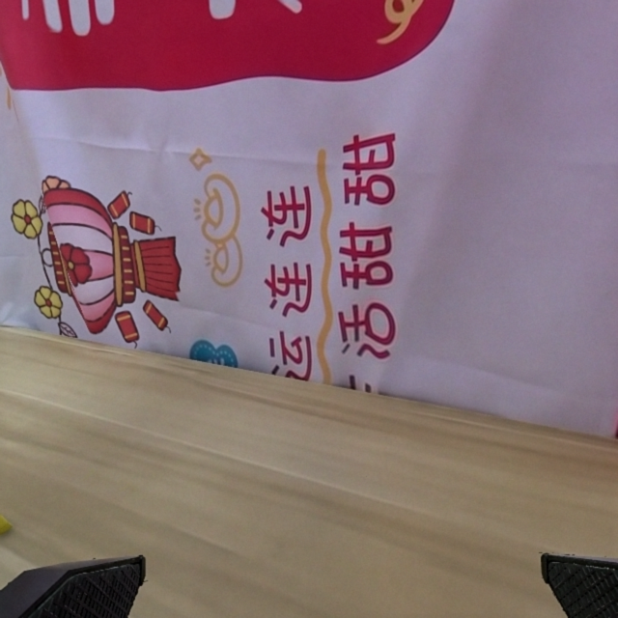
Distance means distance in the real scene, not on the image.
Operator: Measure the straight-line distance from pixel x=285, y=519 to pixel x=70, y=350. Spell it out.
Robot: Four hundred sixty-eight millimetres.
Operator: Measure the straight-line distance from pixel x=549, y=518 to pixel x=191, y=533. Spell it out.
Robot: Two hundred forty-eight millimetres.
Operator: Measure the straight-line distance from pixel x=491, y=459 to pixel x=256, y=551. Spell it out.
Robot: Two hundred seven millimetres.
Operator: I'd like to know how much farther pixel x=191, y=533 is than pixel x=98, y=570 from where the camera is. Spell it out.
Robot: Two hundred fifteen millimetres.
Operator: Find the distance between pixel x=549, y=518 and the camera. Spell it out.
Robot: Two hundred ninety-one millimetres.
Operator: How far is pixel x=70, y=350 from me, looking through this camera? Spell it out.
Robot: Six hundred fourteen millimetres.
